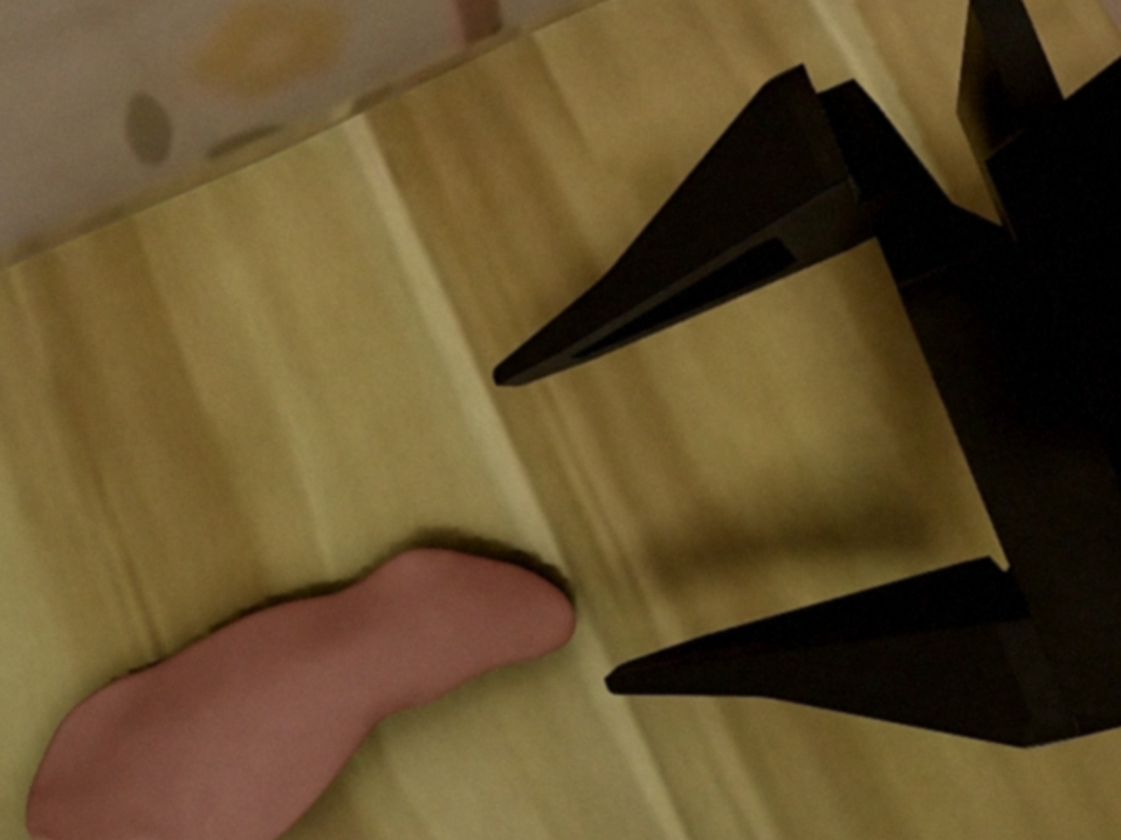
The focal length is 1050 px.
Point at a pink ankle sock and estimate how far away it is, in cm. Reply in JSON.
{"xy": [154, 755], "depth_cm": 27.0}
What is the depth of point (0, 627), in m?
0.31
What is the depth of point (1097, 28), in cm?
30.2
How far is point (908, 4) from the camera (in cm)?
31.1
